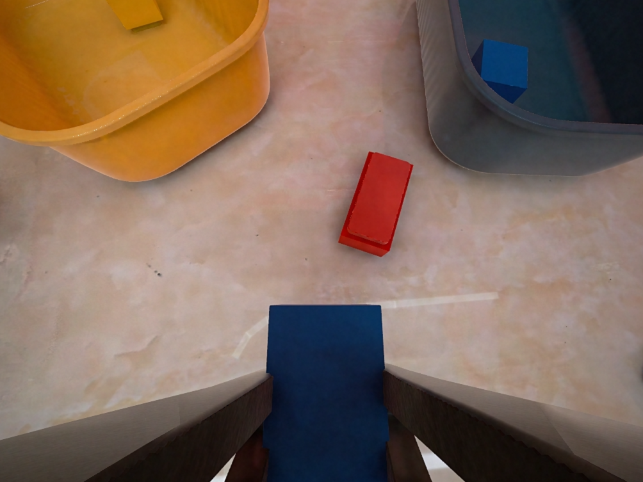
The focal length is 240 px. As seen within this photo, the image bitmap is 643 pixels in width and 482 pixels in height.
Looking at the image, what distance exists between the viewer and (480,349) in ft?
0.494

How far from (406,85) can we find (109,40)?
0.260 metres

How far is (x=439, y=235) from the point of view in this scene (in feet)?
0.556

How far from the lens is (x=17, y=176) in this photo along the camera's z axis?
17.6 centimetres

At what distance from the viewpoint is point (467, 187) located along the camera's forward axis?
7.08 inches

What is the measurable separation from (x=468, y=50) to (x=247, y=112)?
0.204 m

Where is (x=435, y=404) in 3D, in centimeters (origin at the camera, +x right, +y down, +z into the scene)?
(1.7, 2.5, 3.6)

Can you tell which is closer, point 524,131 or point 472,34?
point 524,131

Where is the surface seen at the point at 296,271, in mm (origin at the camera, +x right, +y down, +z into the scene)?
(-17, 21, 161)

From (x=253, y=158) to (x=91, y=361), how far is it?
16.8 cm

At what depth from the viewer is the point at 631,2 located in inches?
7.00

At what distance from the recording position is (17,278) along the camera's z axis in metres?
0.157

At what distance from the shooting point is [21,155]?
18.1cm

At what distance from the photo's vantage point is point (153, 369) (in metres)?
0.145

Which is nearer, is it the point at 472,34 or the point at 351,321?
the point at 351,321

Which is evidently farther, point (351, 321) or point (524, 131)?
point (524, 131)

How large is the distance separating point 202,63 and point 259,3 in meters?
0.051
